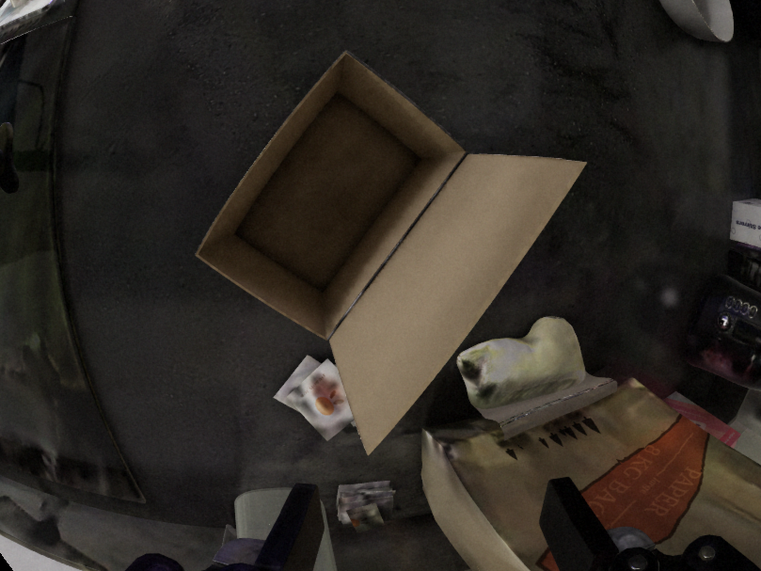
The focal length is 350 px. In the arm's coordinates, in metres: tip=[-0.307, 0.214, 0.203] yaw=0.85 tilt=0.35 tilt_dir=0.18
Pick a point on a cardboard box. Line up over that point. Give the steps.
Cardboard box: at (357, 261)
Where the gripper would land: (354, 299)
Gap right in the image ~ -0.001 m
Gap up in the image ~ 0.042 m
Image right, in the arm's axes = (cos(yaw), sin(yaw)) = (cos(0.85), sin(0.85)) = (0.660, 0.751)
Image up, in the arm's axes = (-sin(yaw), cos(yaw)) = (-0.751, 0.660)
Move = gap right * image right + gap up * image up = -0.001 * (0.660, 0.751) + 0.042 * (-0.751, 0.660) = (-0.032, 0.027) m
Goal = tip + move = (-0.307, 0.214) + (-0.032, 0.027) = (-0.339, 0.241) m
Length of the move = sqrt((-0.032)**2 + 0.027**2) = 0.042 m
Already lined up (within 0.02 m)? 0.042 >= 0.02, so no
